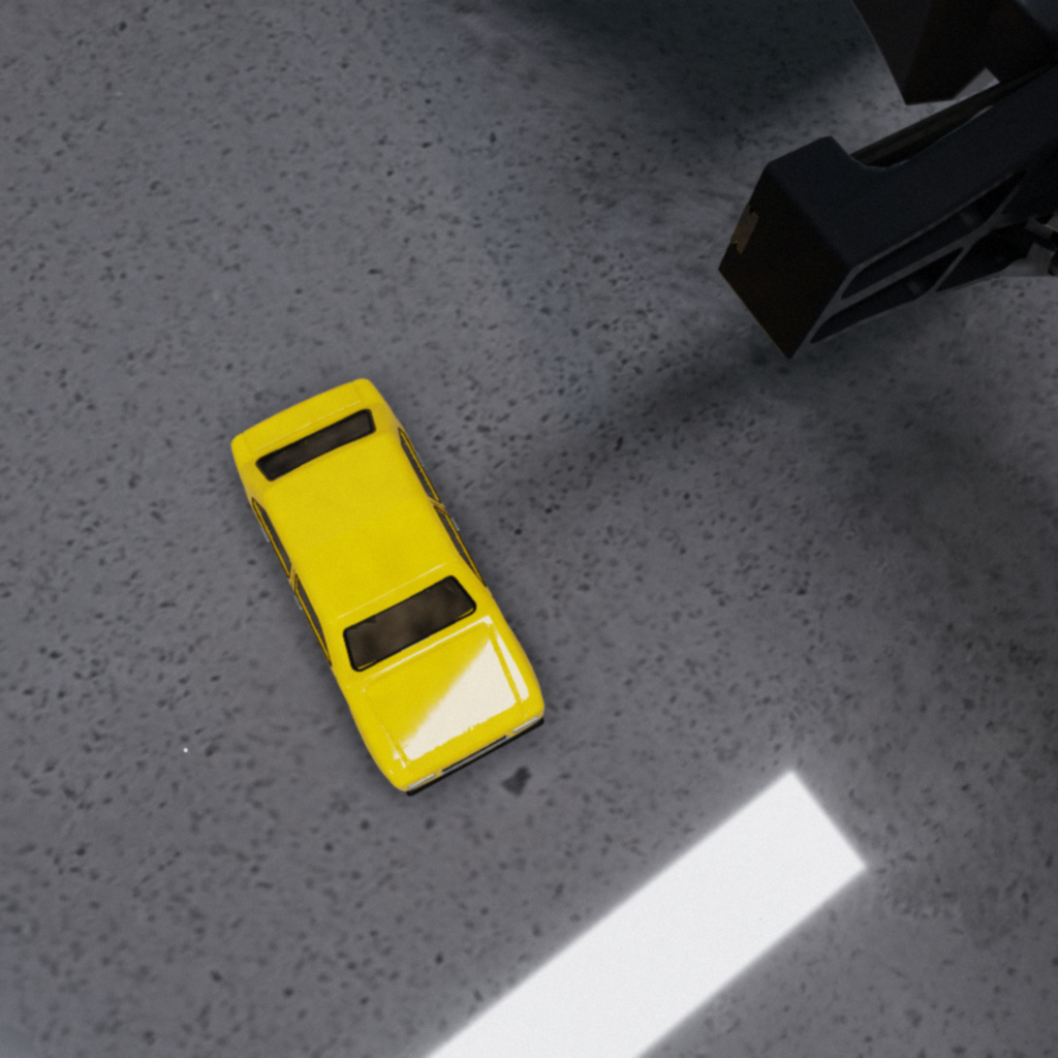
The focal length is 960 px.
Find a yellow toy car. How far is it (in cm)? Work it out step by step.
Pixel: (341, 473)
Edge pixels: (297, 404), (476, 761)
Apparent size = √((476 - 297)² + (761 - 404)²) = 399 px
Real size ≈ 10.4 cm
Distance from the camera = focal length · real size / apparent size = 960 · 10.4 / 399 = 25.0 cm
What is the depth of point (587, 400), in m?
0.284
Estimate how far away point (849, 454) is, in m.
0.281
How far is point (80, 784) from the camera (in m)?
0.249
